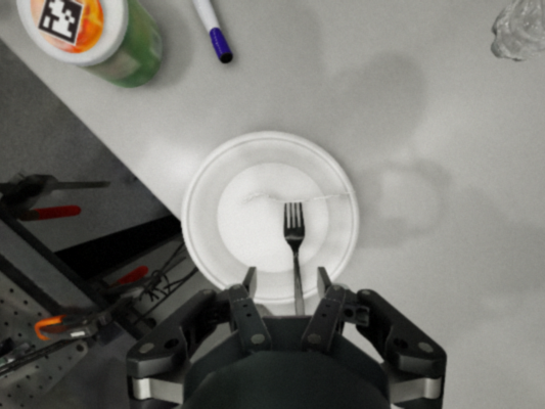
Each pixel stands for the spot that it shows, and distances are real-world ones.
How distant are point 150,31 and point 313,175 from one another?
25.0cm

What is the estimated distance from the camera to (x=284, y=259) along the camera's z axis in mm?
291

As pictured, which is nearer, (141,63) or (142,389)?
(142,389)

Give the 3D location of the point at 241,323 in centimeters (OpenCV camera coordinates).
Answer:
(-1.5, 5.9, 10.3)

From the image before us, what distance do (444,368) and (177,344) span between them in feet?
0.387

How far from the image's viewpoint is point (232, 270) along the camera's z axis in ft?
0.947

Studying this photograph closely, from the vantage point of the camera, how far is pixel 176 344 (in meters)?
0.099

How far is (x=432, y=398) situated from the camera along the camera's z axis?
3.23 inches

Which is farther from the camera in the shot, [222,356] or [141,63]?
[141,63]

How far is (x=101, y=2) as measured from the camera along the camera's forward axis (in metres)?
0.205

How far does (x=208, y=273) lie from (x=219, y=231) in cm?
5.6

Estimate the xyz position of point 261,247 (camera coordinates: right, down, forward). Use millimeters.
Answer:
(-15, 61, 292)

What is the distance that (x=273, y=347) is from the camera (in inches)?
3.73

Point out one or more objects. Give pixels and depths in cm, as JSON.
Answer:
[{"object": "black fork", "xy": [294, 235], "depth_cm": 26.1}, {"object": "thick white marker", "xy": [202, 11], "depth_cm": 24.3}, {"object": "green tub", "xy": [115, 61], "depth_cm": 22.8}]

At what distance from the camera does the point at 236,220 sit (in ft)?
0.952

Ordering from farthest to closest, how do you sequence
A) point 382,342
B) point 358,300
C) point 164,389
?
point 358,300, point 382,342, point 164,389

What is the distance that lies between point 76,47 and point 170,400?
0.964 feet

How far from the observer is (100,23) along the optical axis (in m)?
0.204
